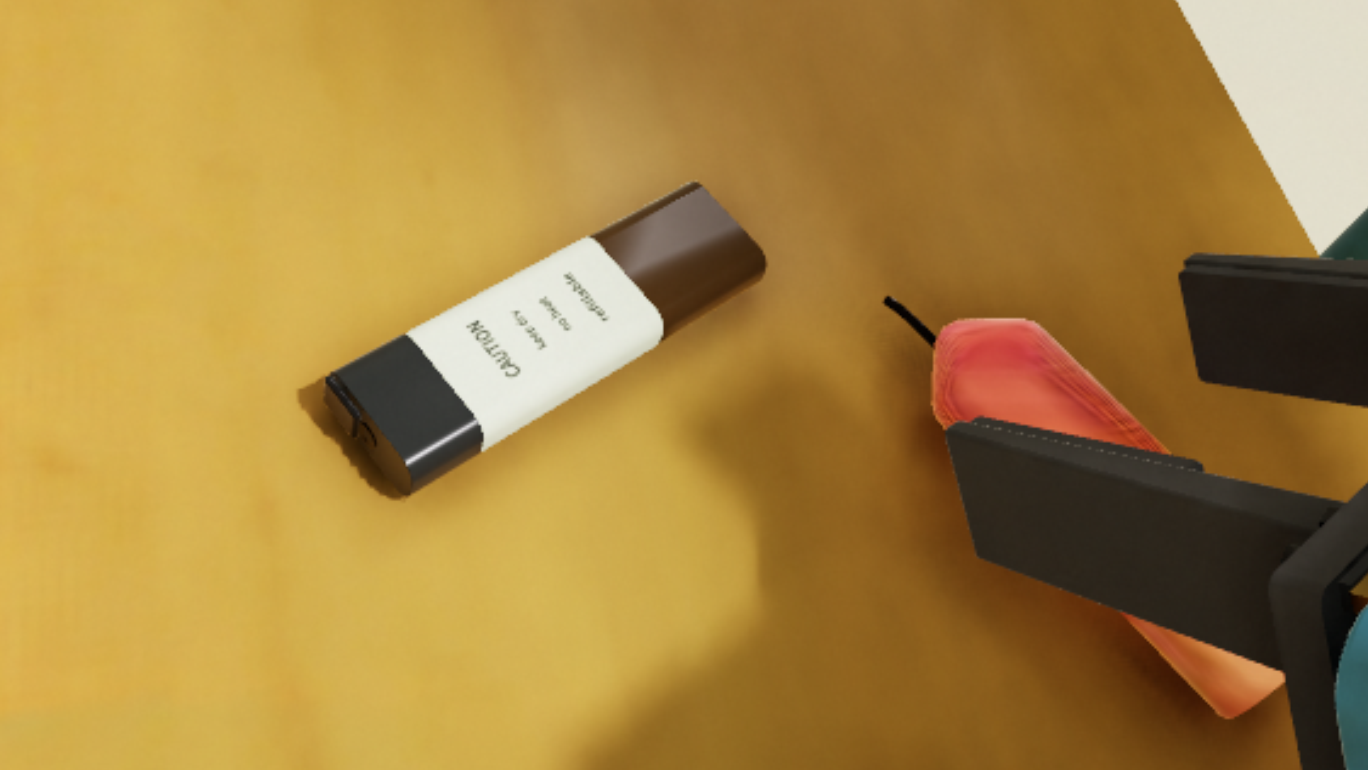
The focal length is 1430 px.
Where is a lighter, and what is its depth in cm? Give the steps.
Location: (688, 236)
Edge pixels: (512, 275), (581, 391)
Apparent span = √((581 − 512)² + (391 − 275)²) = 135 px
Actual span ≈ 2.4 cm
Depth = focal length × actual span ÷ apparent span = 1430 × 2.4 ÷ 135 = 25.4 cm
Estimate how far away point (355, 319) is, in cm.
25.7
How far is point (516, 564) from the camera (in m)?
0.237
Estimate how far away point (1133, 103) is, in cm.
34.2
